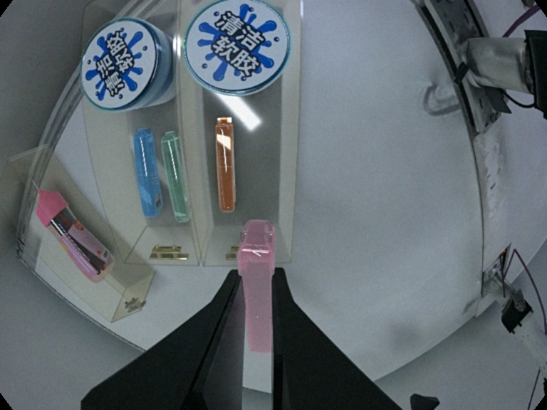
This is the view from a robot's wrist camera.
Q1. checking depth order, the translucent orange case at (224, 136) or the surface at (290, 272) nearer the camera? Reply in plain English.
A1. For the translucent orange case at (224, 136) versus the surface at (290, 272), closer to the camera is the translucent orange case at (224, 136).

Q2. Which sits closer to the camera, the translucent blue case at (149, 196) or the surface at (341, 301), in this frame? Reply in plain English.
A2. Between the translucent blue case at (149, 196) and the surface at (341, 301), the one that comes first in depth is the translucent blue case at (149, 196).

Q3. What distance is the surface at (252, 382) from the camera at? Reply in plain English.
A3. Looking through the camera, the surface at (252, 382) is about 48.7 centimeters away.

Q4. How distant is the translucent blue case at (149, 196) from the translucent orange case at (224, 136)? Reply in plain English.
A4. The segment joining the translucent orange case at (224, 136) and the translucent blue case at (149, 196) has a length of 9.1 centimeters.

